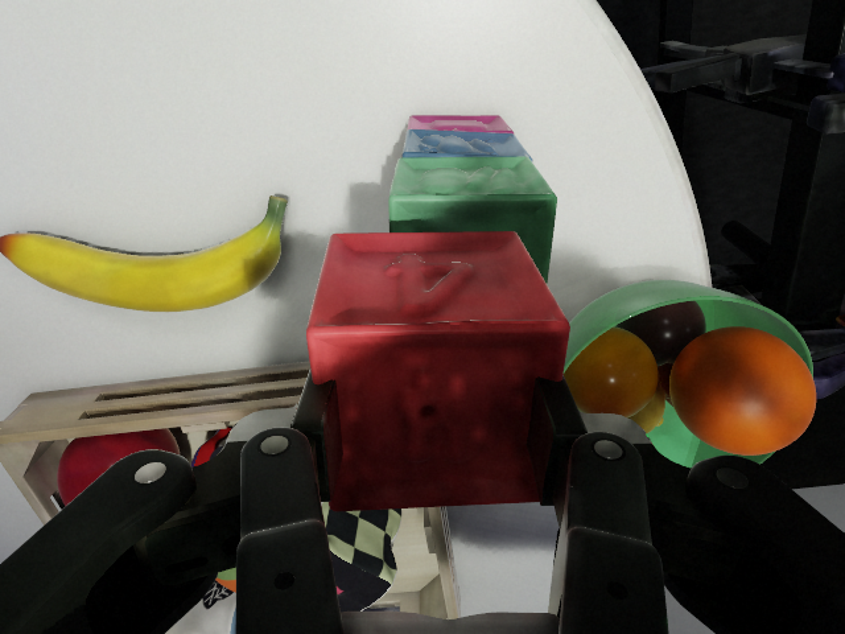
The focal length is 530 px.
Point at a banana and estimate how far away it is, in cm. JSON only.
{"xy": [50, 256], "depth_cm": 32.2}
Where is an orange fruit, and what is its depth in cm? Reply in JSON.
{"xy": [722, 374], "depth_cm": 28.0}
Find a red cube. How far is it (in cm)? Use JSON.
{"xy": [450, 370], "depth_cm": 11.5}
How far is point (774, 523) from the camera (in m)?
0.079
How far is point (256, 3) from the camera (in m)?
0.284
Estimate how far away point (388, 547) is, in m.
0.406
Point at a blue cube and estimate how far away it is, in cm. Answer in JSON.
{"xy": [486, 145], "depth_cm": 24.0}
